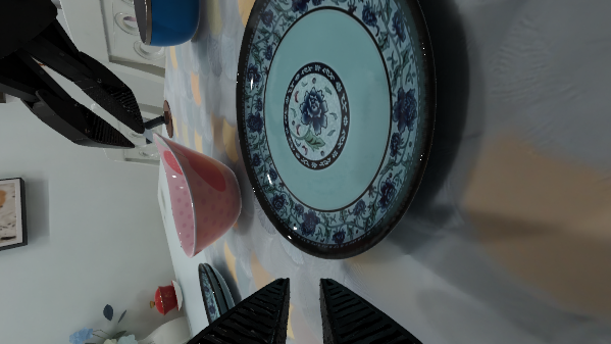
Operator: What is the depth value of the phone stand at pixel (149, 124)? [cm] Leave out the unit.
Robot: 60.7
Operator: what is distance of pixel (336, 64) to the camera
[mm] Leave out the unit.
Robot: 144
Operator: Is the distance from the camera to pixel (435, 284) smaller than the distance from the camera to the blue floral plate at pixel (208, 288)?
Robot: yes
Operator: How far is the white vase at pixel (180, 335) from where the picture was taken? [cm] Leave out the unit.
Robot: 89.2
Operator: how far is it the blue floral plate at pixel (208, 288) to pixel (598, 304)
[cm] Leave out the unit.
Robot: 51.7
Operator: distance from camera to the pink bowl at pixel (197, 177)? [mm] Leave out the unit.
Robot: 252
